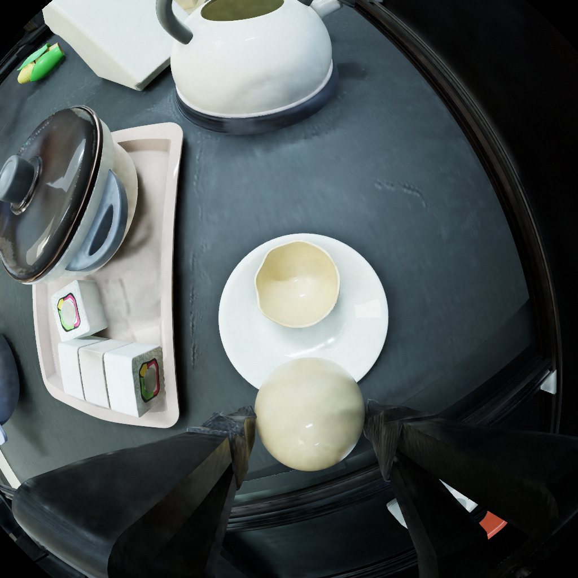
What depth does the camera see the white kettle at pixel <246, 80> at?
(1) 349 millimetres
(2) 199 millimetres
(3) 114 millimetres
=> (3)
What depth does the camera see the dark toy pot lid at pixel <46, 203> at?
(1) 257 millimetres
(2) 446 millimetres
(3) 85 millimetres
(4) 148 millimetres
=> (3)
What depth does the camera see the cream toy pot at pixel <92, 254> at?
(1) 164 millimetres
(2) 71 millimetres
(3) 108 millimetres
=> (3)
